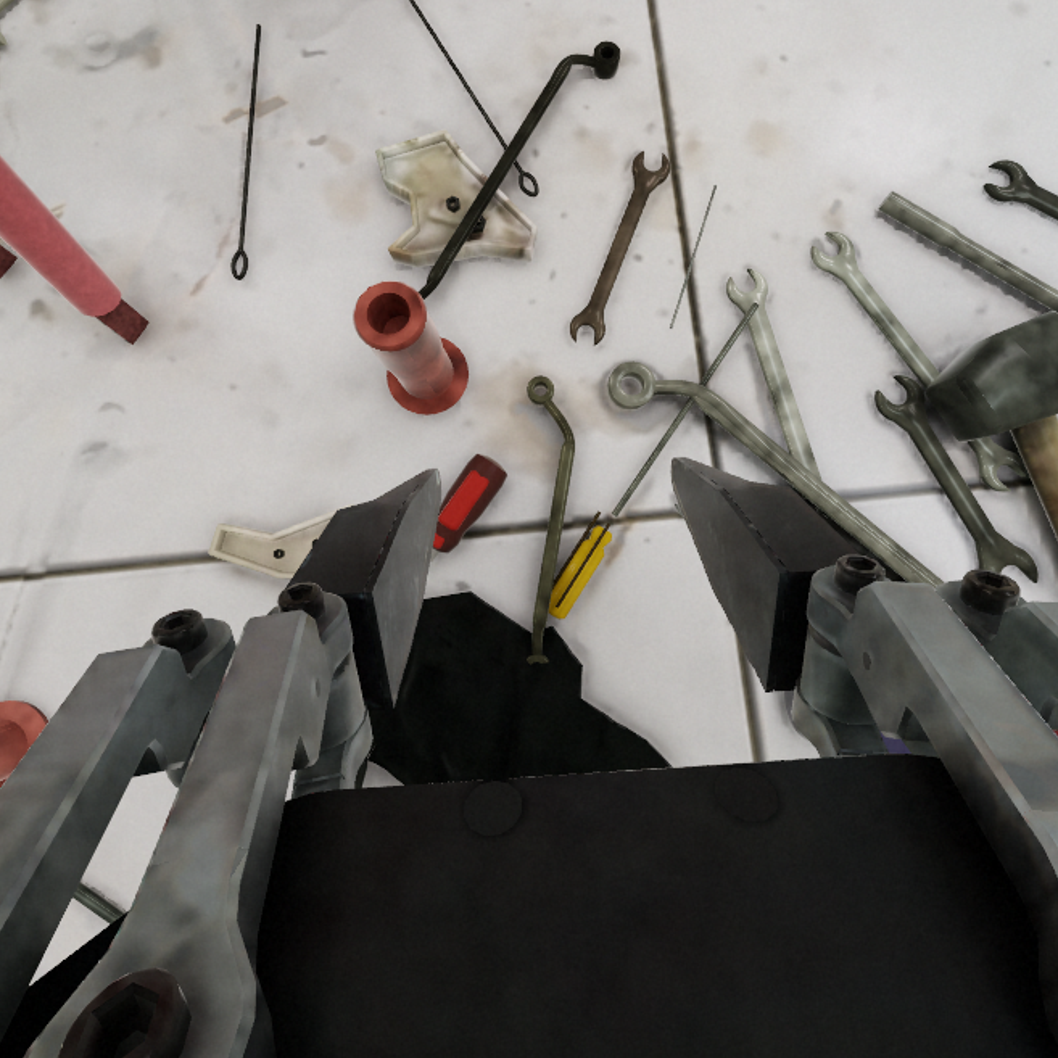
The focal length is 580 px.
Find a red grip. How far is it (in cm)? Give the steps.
Position in the image: (413, 350)
Edge pixels: (383, 365), (437, 329)
Size in the image = √((437 − 383)² + (365 − 329)²) = 65 px
True size ≈ 2.8 cm
Distance from the camera = focal length × true size ÷ size in the image = 580 × 2.8 ÷ 65 = 25.0 cm
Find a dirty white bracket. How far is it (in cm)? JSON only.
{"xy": [443, 190], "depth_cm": 31.5}
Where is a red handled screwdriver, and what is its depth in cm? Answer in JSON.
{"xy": [474, 487], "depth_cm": 27.9}
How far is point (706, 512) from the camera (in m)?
0.110
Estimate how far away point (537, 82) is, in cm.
33.3
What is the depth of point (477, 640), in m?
0.279
